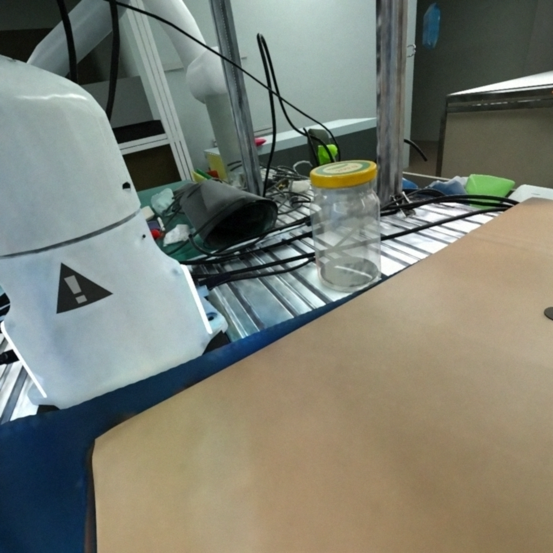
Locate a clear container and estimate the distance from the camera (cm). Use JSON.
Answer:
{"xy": [345, 238], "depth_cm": 31.2}

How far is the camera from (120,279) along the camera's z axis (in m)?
0.221

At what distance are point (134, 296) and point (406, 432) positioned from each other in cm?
20.9

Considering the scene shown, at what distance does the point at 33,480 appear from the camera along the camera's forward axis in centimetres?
21.1

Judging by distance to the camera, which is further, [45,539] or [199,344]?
[199,344]

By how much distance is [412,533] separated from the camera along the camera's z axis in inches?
5.75

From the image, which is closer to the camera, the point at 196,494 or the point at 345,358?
the point at 196,494

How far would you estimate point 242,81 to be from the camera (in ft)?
1.845

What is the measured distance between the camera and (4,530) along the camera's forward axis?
0.186 meters

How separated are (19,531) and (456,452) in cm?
26.5

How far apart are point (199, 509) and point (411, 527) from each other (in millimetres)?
112

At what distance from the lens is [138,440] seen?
0.217 meters

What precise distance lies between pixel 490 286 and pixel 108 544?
1.133 feet

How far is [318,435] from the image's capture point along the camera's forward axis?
19.6 centimetres

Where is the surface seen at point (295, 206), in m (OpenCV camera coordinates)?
(0.048, -0.177, 0.762)

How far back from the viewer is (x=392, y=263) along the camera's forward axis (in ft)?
1.269

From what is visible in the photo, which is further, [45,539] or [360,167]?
[360,167]

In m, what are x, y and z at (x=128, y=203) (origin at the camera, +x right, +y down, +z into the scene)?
(-0.108, -0.054, 0.223)
